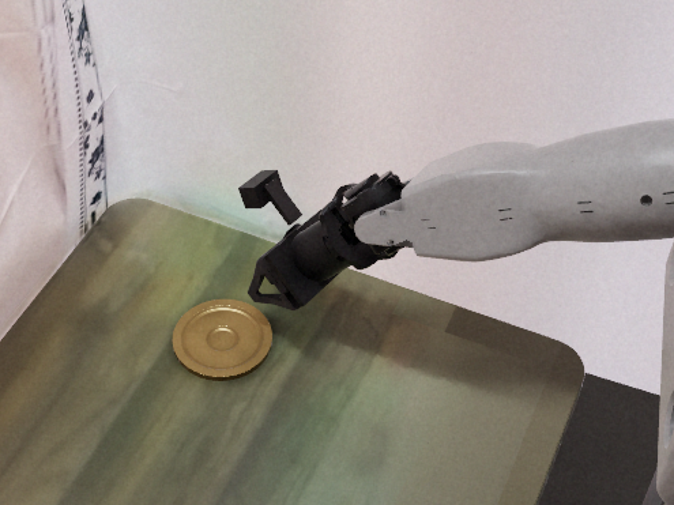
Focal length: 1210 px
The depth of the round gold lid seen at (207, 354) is 1.3 m.
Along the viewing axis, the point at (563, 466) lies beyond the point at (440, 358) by 0.8 m.
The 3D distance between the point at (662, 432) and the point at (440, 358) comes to 0.7 m.
